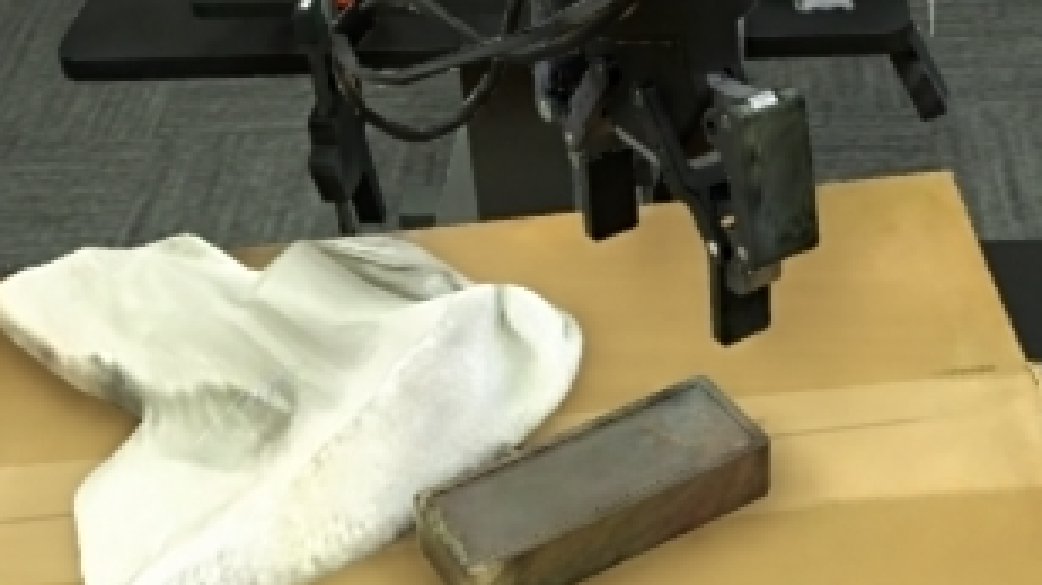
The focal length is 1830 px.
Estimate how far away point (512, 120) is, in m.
1.427
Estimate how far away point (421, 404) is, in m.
0.739
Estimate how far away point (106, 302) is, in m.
0.796
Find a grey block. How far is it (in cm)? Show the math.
Pixel: (651, 451)
Opposite edges: (433, 567), (753, 420)
Size in pixels = √((753 − 433)² + (567 − 420)²) = 352 px
Actual size ≈ 13.5 cm
Distance = focal length × actual size / size in pixels = 1830 × 13.5 / 352 = 70.2 cm
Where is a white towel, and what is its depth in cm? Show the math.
Pixel: (306, 437)
Opposite edges: (122, 443), (561, 307)
Size in pixels = √((561 − 122)² + (443 − 307)²) = 460 px
Actual size ≈ 19.0 cm
Distance = focal length × actual size / size in pixels = 1830 × 19.0 / 460 = 75.6 cm
